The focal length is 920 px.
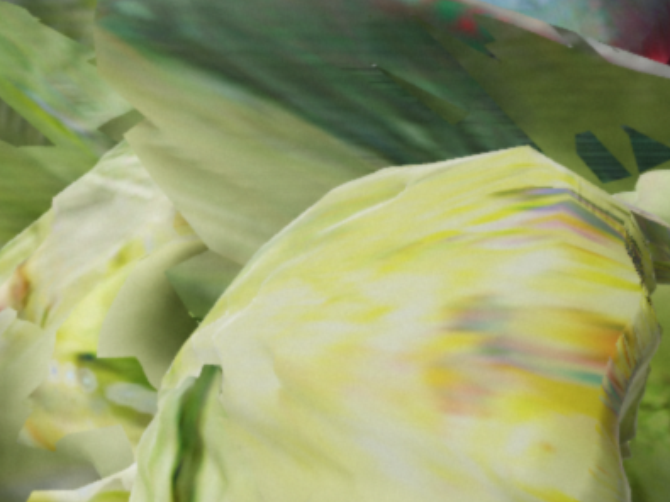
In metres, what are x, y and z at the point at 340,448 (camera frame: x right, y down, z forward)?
(0.001, 0.026, 0.120)

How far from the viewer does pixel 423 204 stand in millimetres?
146

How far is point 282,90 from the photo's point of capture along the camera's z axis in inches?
10.20

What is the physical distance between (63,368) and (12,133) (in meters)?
0.108

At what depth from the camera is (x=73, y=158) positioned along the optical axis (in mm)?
343

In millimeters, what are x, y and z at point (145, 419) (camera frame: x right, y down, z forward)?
(-54, 48, 262)

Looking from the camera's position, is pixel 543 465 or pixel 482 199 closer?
pixel 543 465

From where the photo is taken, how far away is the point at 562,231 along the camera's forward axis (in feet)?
0.416

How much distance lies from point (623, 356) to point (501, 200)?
0.103 feet

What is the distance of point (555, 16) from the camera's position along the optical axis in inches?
21.46

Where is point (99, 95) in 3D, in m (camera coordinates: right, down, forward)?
(-0.080, -0.053, 0.317)

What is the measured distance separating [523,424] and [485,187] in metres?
0.045

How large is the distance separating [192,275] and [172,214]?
0.98 inches

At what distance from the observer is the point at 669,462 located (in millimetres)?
245

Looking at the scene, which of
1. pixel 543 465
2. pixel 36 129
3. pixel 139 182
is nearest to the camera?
pixel 543 465

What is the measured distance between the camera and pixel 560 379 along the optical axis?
11.4 cm

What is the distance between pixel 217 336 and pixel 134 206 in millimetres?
155

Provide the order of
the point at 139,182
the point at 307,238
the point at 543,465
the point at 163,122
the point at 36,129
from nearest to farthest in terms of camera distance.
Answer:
1. the point at 543,465
2. the point at 307,238
3. the point at 163,122
4. the point at 139,182
5. the point at 36,129

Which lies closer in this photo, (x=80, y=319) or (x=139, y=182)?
(x=80, y=319)

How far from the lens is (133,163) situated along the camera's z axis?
0.972 ft

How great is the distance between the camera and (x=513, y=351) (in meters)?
0.116

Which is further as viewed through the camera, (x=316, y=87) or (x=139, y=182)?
(x=139, y=182)

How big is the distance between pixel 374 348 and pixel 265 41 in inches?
5.78
